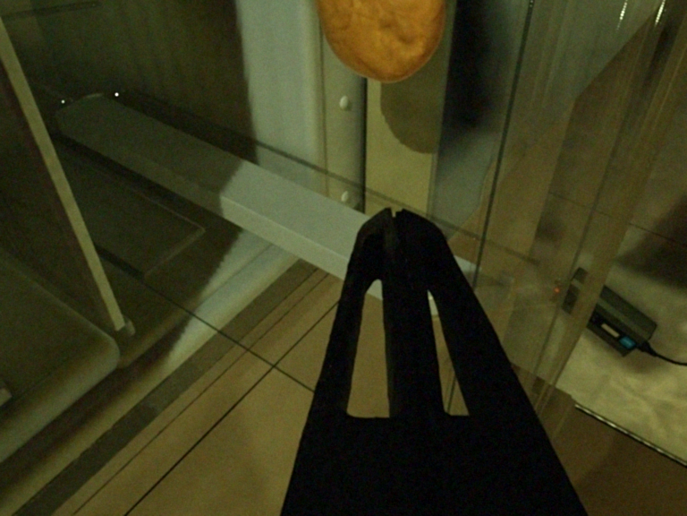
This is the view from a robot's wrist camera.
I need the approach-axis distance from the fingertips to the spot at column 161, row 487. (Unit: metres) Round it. approximately 0.13 metres
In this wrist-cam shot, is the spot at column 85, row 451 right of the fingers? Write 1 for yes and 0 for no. 0
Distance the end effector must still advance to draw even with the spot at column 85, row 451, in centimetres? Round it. approximately 8 centimetres
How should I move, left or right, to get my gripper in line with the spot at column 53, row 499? left
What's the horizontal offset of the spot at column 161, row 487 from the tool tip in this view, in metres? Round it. 0.15 metres left
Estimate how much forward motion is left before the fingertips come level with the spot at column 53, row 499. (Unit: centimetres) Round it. approximately 6 centimetres
